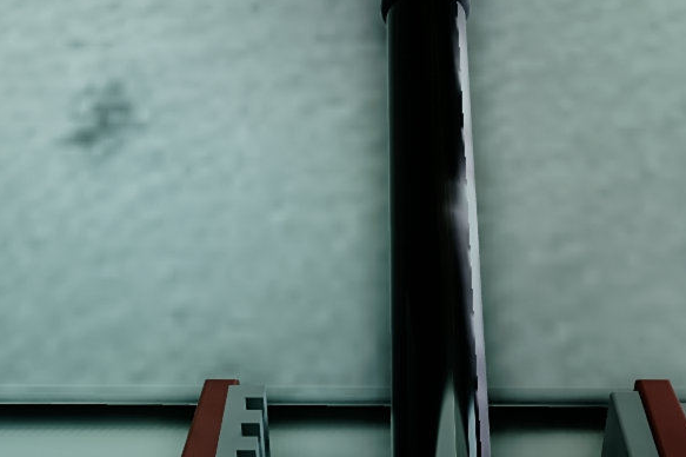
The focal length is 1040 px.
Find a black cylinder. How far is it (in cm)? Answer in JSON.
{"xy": [437, 297], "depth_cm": 11.9}
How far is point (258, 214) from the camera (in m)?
0.137
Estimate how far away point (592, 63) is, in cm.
14.9
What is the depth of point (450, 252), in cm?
12.2
